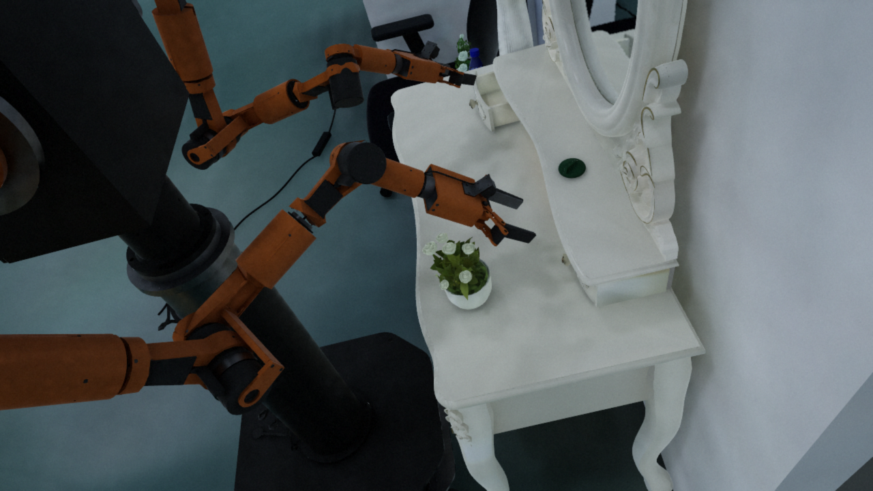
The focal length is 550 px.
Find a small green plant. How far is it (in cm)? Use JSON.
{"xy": [470, 280], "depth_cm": 95.8}
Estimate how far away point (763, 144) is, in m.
0.66
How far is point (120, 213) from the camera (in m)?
0.59
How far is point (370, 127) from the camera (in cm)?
204.4
